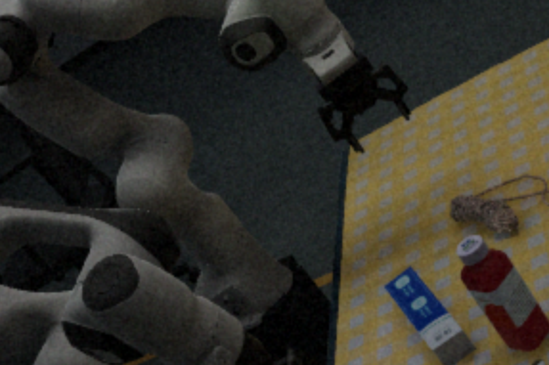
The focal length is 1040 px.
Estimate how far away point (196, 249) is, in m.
1.881
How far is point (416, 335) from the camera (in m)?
1.662
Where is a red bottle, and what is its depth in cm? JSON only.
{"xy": [513, 300], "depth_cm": 143.2}
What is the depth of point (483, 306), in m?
1.456
